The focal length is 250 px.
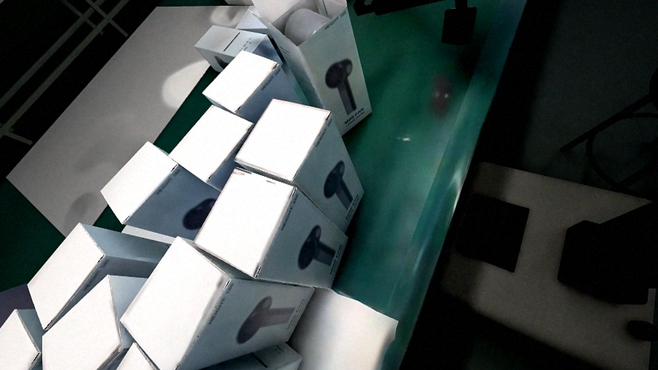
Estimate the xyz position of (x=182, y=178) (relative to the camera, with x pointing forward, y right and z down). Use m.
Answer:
(0.260, -0.152, -0.007)

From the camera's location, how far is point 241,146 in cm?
24.1

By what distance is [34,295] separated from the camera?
0.24 meters

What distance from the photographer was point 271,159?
214 mm

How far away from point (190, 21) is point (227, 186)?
810 millimetres

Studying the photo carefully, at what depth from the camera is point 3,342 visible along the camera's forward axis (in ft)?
0.73

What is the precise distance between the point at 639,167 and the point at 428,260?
1.14 metres

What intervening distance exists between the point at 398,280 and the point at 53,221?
0.75 metres

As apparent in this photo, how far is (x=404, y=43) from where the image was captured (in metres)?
0.47

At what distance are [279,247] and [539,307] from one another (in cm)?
81.0

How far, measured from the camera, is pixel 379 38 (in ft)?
1.61

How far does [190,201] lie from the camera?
0.923 ft

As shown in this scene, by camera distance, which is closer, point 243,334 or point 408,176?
point 243,334

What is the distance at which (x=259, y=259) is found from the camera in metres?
0.18

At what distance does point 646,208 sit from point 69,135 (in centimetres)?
132.3

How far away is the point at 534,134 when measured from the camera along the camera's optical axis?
3.459 ft

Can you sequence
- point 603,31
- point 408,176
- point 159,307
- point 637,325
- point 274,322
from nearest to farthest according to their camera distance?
point 159,307, point 274,322, point 408,176, point 637,325, point 603,31

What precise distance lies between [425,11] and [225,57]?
15.86 inches

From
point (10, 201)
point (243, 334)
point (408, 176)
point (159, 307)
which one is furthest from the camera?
point (10, 201)

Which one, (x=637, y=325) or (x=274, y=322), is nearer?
(x=274, y=322)

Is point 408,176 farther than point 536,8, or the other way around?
point 536,8

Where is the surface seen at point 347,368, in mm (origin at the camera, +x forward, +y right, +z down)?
(295, 21, 208)

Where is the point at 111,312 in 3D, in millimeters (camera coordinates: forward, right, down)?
(201, -173, 100)
